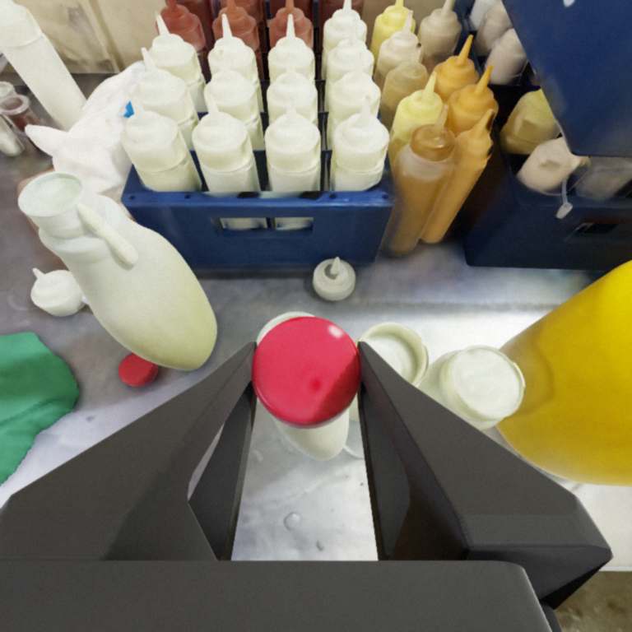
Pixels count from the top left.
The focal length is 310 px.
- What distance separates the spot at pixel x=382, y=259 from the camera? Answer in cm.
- Approximately 42.6 cm
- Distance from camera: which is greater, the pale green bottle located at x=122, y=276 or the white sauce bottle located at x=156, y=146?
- The white sauce bottle
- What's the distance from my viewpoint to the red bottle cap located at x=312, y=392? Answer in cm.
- Approximately 9.9 cm
